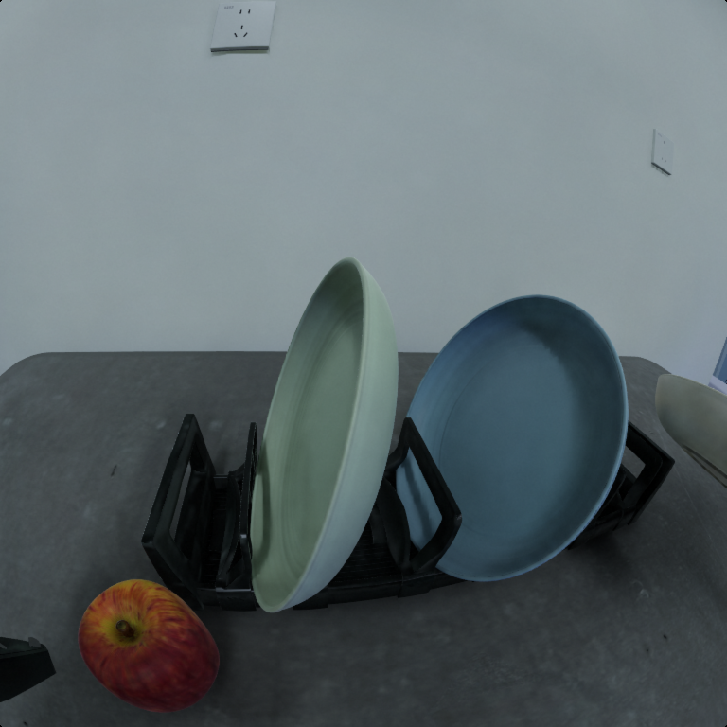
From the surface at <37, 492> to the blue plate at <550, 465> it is 16.4 in.
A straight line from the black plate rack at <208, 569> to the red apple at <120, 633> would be 3.5 in long.
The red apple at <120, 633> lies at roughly 4.0 in from the camera.
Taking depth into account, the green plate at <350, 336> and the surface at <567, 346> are 5.6 in apart.
